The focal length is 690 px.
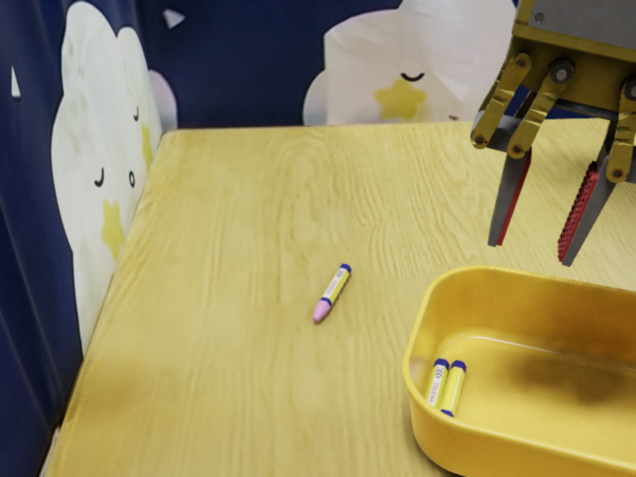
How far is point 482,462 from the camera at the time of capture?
429 mm

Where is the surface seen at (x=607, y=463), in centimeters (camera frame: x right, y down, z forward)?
(16.2, 12.6, 38.4)

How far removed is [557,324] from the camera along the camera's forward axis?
531 millimetres

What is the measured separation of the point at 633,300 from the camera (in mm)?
502

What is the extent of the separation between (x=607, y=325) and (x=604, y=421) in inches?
2.89

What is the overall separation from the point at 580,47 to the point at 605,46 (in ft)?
0.036

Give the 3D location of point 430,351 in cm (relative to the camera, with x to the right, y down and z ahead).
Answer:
(8.5, 8.6, 51.9)

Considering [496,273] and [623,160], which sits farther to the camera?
[496,273]

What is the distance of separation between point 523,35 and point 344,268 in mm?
328

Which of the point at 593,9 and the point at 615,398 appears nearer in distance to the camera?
the point at 593,9

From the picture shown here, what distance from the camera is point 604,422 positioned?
1.586ft

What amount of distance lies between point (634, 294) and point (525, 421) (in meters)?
0.124

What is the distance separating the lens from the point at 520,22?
32.1cm

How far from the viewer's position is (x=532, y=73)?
0.340 meters

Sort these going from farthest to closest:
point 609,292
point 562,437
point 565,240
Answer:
1. point 609,292
2. point 562,437
3. point 565,240

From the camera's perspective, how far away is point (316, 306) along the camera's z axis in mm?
580

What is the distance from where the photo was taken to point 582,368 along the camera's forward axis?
1.725ft

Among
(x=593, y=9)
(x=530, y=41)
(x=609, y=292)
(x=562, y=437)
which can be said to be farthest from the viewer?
(x=609, y=292)

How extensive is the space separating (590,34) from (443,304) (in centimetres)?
26.1

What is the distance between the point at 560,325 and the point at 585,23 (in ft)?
0.923

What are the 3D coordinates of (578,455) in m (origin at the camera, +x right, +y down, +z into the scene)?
(0.148, 0.123, 0.389)

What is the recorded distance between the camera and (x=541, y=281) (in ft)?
1.704
